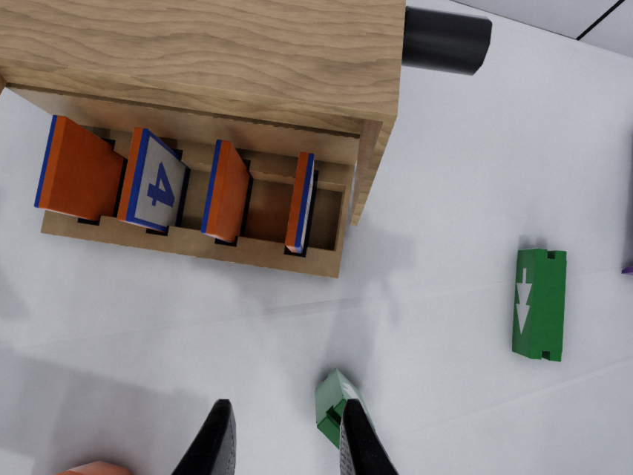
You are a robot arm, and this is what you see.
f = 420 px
Query: From the camera's point of view, which is nearer: the spacer at 542,331 or the number tile at 295,220? Reply in plain English.
Result: Should be the number tile.
Query: From the camera's point of view, which is nearer: the point at 122,135 or the point at 35,81? Reply in plain English.
Result: Should be the point at 35,81.
Query: From the camera's point of view, which is nearer: the point at 156,33 or the point at 213,254? Reply in plain English.
Result: Should be the point at 156,33.
Query: From the camera's point of view, which is nearer: the point at 620,249 or the point at 309,41? Reply in plain English.
Result: Should be the point at 309,41.
